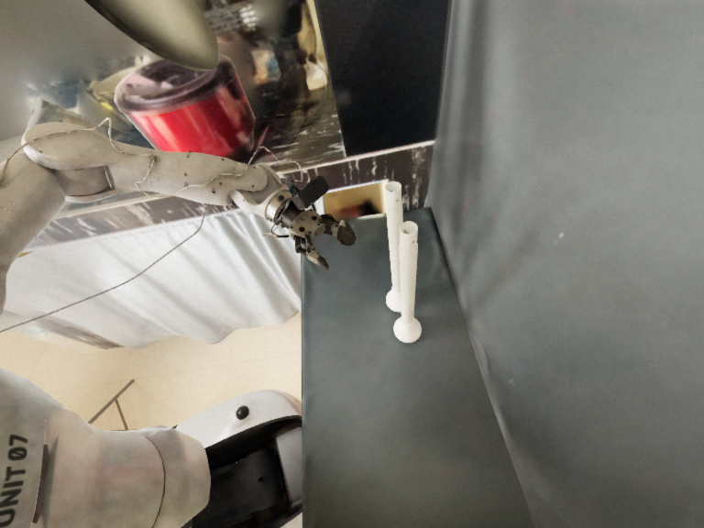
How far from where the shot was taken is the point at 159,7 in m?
0.454

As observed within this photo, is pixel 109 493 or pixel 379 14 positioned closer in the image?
pixel 109 493

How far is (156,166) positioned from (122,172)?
5.7 cm

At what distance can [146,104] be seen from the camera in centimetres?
64.8

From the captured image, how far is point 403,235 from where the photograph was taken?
0.376 meters

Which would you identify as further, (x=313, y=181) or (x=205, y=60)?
(x=205, y=60)

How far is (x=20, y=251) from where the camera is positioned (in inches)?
16.68

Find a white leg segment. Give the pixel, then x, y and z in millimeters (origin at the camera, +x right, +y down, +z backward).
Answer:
(405, 324), at (120, 134, -638)

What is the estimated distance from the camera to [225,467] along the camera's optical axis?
1001 mm

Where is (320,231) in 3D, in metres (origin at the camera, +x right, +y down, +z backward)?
(-0.069, -0.070, -0.620)

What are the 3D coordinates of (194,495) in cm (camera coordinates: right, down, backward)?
(-30.8, 45.3, -56.1)

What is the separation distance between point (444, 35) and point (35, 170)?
753 mm

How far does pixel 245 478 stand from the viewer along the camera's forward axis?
1.025m

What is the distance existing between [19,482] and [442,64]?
872 millimetres

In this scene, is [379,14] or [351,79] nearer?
[379,14]

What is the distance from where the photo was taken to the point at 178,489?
1.709ft

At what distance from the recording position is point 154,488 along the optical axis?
1.573ft

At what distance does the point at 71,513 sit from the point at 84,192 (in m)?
0.485
